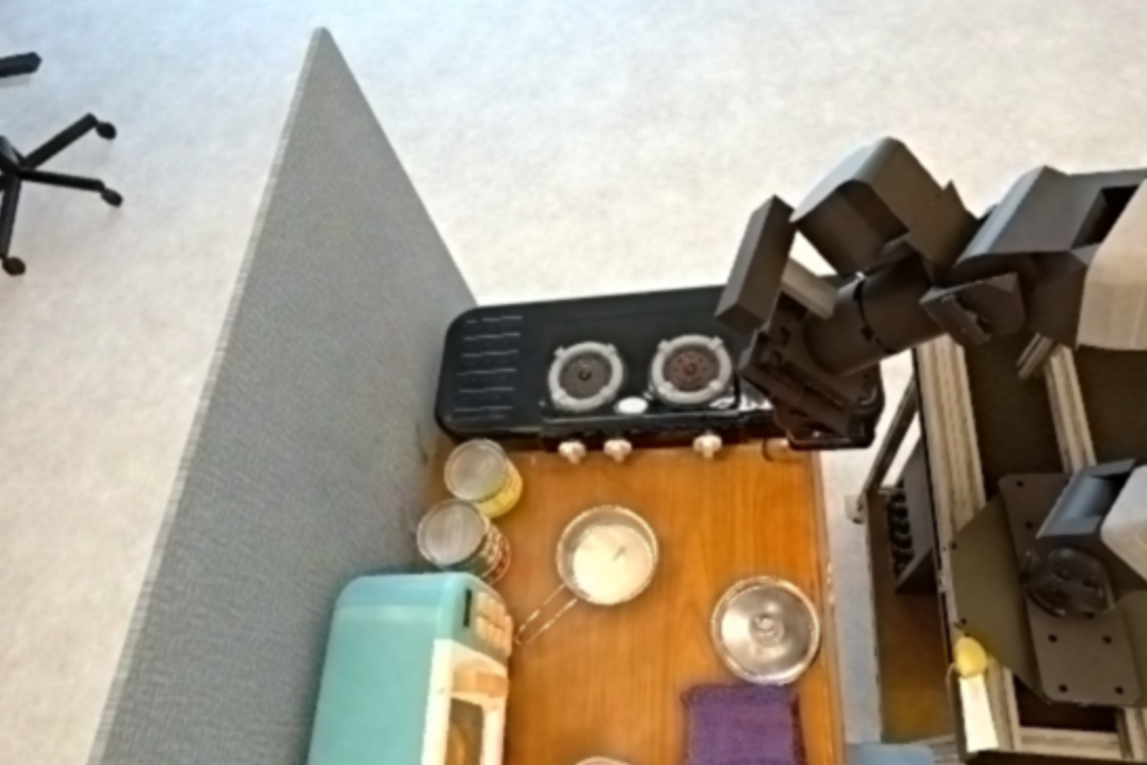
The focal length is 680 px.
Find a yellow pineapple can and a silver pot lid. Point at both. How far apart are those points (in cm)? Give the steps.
Yellow pineapple can: pixel (464, 472), depth ~ 69.7 cm
Silver pot lid: pixel (766, 644), depth ~ 61.8 cm
Offset across the image ~ 33.0 cm
Depth offset = 69.7 - 61.8 = 7.9 cm
Distance = sqrt(offset across the image**2 + depth offset**2) = sqrt(33.0**2 + 7.9**2) = 33.9 cm
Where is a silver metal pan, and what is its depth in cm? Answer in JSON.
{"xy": [598, 569], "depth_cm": 67.9}
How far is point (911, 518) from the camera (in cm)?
99.1
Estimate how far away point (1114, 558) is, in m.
0.46
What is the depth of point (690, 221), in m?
1.73
